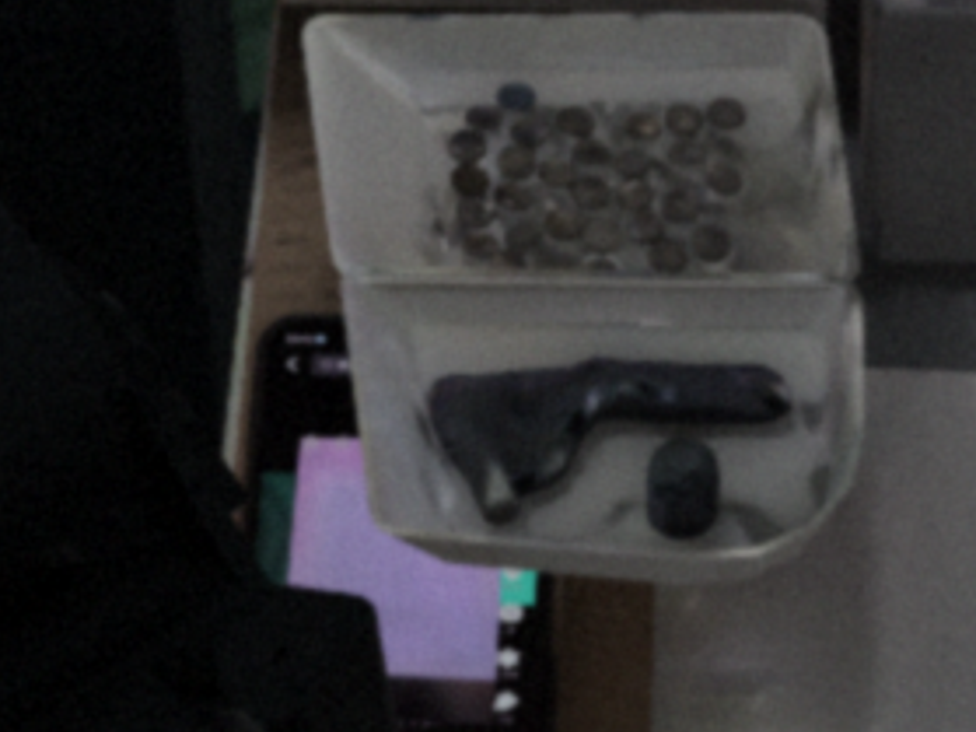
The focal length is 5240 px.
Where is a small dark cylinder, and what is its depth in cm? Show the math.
Position in the image: (669, 499)
Edges: (683, 438), (683, 538)
Size in pixels = 538 − 438 = 100 px
True size ≈ 2.4 cm
Depth = focal length × true size ÷ size in pixels = 5240 × 2.4 ÷ 100 = 125.8 cm
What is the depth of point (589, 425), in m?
1.262
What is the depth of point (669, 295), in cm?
128.5
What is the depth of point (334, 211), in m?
1.296
